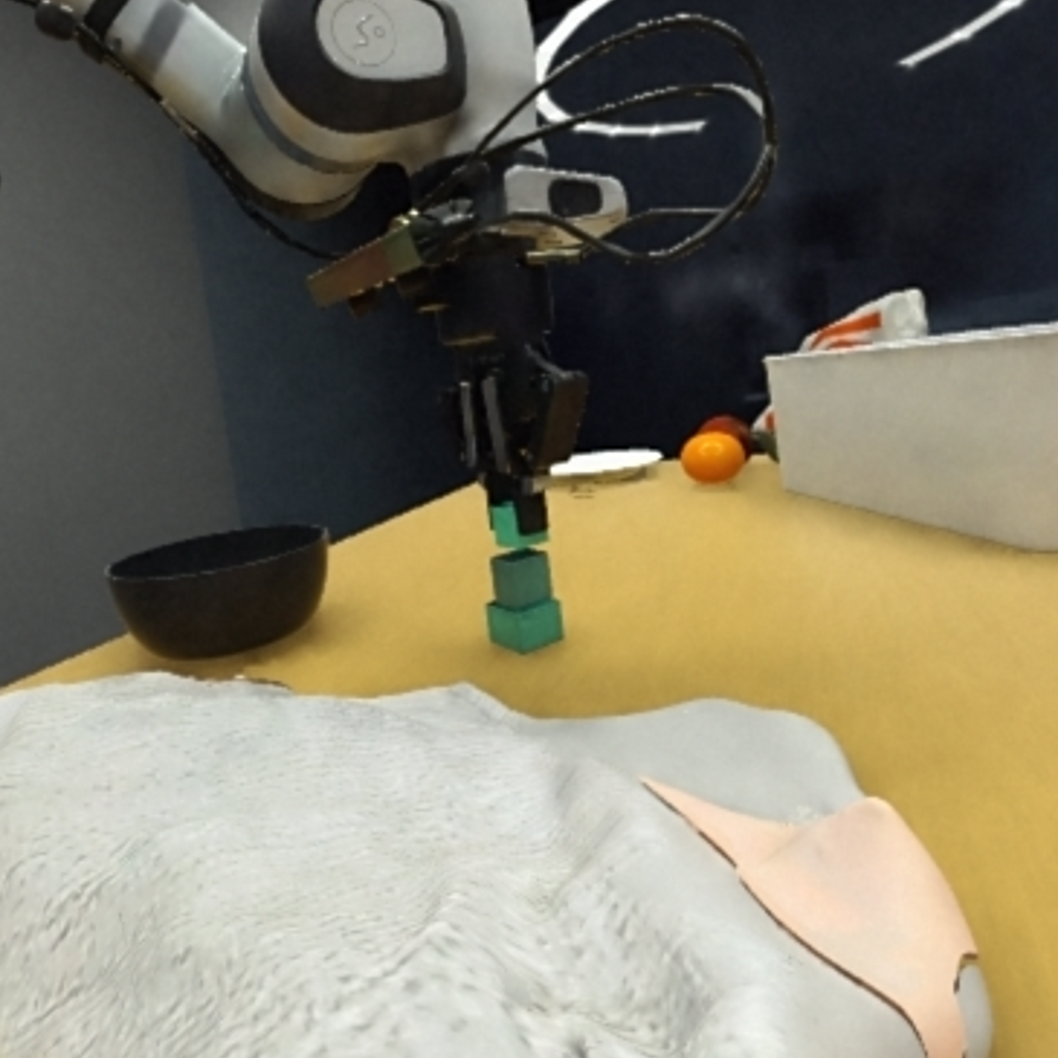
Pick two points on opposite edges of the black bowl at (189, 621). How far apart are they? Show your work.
Actual size ≈ 15.0 cm
Edges: (119, 615), (327, 573)
Apparent size = √((327 - 119)² + (615 - 573)²) = 212 px
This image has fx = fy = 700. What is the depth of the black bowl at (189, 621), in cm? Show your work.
Depth = focal length × actual size / apparent size = 700 × 15.0 / 212 = 49.5 cm
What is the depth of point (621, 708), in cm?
36.3
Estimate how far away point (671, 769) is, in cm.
27.5
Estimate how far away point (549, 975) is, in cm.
16.8
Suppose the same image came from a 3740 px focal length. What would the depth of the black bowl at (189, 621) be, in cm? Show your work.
Depth = focal length × actual size / apparent size = 3740 × 15.0 / 212 = 264.6 cm
